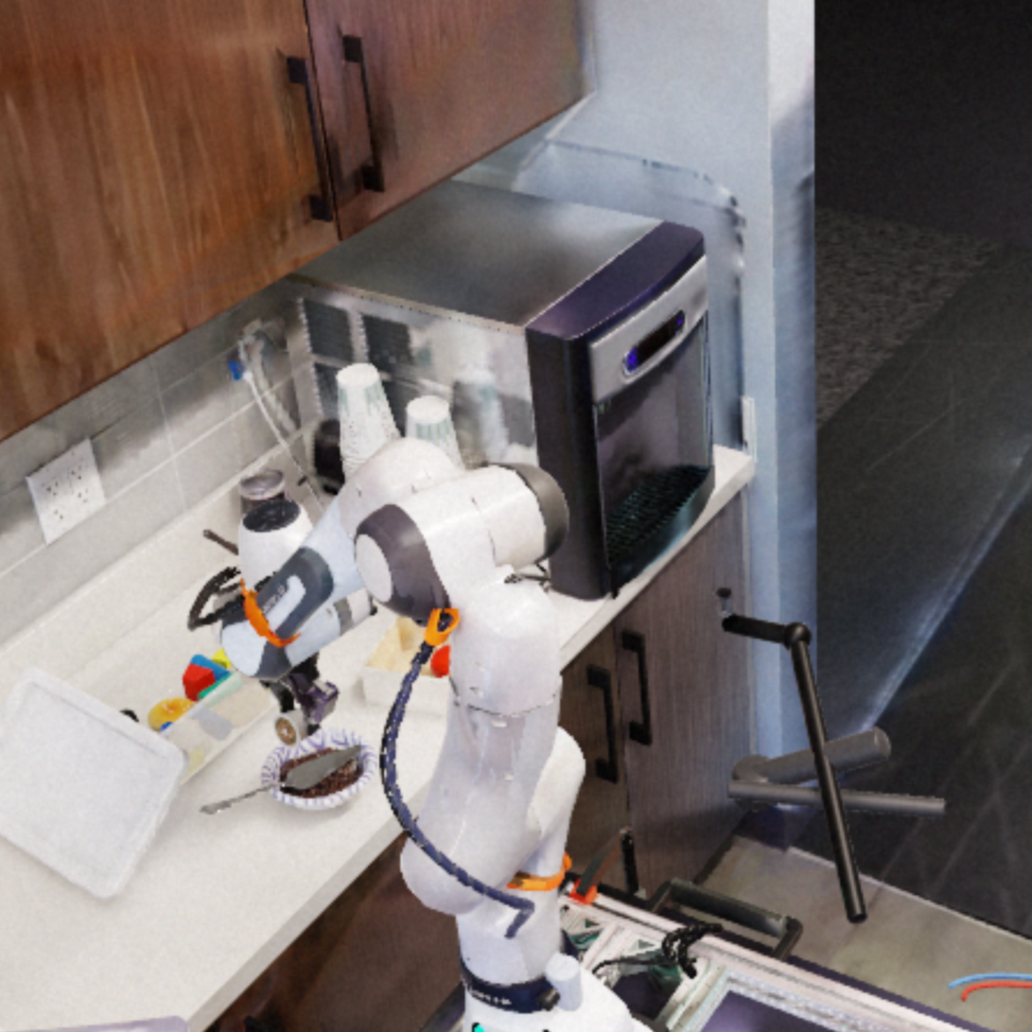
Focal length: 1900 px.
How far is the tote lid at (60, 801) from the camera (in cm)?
236.1
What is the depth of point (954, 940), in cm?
331.8
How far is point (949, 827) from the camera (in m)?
3.557
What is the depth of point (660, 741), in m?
3.087
